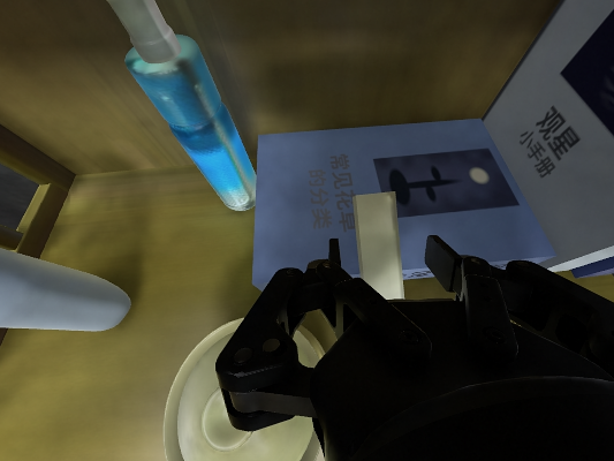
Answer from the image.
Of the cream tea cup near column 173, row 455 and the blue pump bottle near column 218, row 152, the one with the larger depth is the blue pump bottle.
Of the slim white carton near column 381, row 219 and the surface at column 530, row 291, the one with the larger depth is the slim white carton near column 381, row 219.
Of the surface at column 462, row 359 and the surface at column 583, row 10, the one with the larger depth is the surface at column 583, row 10.
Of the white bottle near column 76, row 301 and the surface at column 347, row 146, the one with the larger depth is the surface at column 347, row 146.
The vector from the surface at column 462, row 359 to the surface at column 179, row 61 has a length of 19.5 centimeters.
